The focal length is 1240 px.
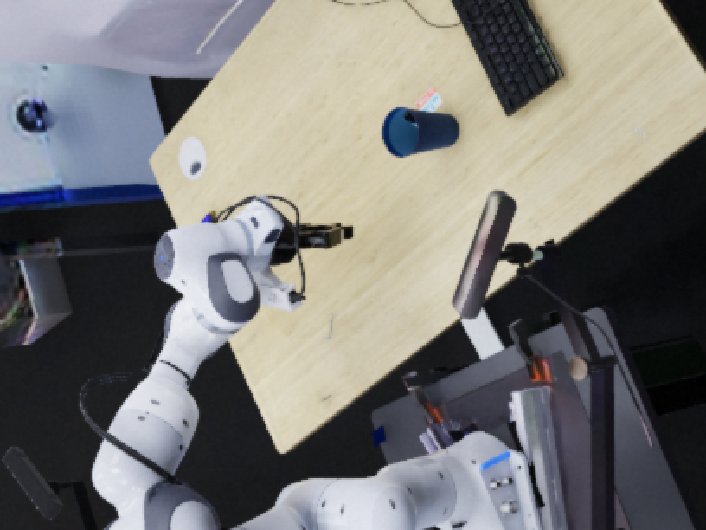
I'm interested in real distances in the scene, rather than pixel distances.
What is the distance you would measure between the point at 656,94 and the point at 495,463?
0.635 metres

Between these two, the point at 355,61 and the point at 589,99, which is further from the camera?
the point at 355,61

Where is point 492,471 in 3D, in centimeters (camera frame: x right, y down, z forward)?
(22.5, 33.5, 202.1)

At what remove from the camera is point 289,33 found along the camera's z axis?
247.1cm

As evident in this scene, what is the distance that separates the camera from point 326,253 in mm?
2459

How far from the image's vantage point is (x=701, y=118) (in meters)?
1.863

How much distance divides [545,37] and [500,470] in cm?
71.0

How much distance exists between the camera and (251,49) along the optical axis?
8.388ft

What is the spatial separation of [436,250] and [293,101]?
467 millimetres

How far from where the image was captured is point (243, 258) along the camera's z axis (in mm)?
1907

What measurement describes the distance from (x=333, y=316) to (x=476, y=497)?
1.933 ft

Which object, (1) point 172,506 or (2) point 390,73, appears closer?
(1) point 172,506

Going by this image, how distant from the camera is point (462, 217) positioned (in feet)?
7.227

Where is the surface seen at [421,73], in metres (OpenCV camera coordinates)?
(0.123, -0.344, 2.238)

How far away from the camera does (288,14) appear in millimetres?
2469

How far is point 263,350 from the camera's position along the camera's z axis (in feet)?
8.607

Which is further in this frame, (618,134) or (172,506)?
(618,134)
